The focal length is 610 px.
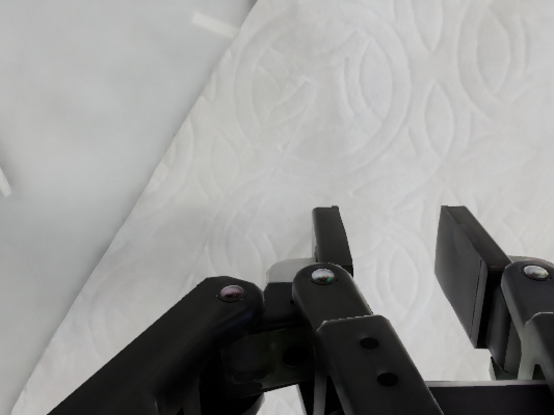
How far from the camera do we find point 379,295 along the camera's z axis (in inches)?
9.00

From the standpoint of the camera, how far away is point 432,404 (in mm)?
81

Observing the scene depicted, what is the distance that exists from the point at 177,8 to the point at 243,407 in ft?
0.422

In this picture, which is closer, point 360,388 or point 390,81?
point 360,388

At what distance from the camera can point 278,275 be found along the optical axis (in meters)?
0.135

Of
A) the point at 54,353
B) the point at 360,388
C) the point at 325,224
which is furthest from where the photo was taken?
the point at 54,353

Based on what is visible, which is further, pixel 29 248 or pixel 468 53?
pixel 29 248

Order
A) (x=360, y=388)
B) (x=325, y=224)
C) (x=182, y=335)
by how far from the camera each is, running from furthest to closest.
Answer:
(x=325, y=224), (x=182, y=335), (x=360, y=388)

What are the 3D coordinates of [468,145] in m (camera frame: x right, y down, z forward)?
(0.065, -0.021, 0.210)

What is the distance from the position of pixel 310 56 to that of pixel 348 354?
0.127 metres

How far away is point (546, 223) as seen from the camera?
0.221m

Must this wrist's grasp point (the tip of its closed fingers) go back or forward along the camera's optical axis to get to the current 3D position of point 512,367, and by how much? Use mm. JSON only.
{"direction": "back", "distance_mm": 42}

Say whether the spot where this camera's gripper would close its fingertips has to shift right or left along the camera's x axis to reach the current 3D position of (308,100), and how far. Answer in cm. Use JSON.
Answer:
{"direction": "left", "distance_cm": 1.9}

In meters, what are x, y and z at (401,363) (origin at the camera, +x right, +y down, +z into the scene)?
(0.018, 0.023, 0.088)

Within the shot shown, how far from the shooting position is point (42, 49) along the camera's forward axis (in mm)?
198

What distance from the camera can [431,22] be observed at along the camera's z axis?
19.4cm

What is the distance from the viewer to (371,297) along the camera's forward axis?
229 millimetres

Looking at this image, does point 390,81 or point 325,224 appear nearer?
point 325,224

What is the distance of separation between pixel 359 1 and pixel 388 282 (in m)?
0.100

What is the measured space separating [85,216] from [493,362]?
5.82 inches

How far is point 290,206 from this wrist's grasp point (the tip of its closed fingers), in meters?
0.055

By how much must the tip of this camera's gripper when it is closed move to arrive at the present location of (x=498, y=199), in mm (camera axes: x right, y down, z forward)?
(49, -11, 48)

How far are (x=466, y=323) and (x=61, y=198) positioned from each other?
14.4cm

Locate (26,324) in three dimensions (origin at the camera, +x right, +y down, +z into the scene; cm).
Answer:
(-9.7, 4.5, 23.6)

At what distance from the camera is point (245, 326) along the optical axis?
112 millimetres

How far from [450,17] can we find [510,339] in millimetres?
111

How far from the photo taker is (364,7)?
190 millimetres
